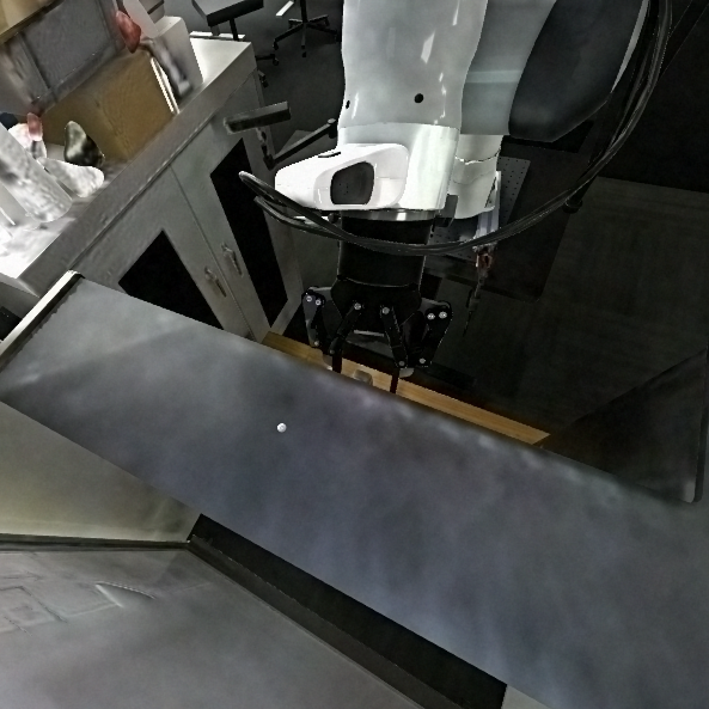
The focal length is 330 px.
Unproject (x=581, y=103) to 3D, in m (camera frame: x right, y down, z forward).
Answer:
(0.148, -0.174, 0.269)

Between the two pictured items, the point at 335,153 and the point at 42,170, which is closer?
the point at 335,153

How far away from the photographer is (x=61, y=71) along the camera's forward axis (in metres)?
0.606

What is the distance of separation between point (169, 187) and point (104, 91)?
0.695 ft

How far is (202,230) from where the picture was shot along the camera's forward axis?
3.283 ft

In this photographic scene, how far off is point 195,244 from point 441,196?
946 millimetres

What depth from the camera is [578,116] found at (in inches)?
11.01

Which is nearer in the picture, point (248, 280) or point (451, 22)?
point (451, 22)

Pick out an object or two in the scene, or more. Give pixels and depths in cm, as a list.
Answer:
- tapered cylinder [20, 170]: 57.0 cm
- grey bin [19, 54]: 53.3 cm

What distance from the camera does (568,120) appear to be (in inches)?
10.99

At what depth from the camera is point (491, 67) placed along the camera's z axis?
10.48 inches

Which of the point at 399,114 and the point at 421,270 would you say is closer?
the point at 399,114

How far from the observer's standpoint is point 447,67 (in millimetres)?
225

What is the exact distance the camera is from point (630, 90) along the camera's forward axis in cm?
26.8

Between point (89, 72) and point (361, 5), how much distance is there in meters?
0.800

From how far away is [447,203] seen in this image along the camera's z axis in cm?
34.1

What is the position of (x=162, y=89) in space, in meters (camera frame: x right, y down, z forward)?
(-0.459, -0.626, 0.772)

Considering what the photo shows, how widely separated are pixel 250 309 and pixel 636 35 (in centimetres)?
130.4
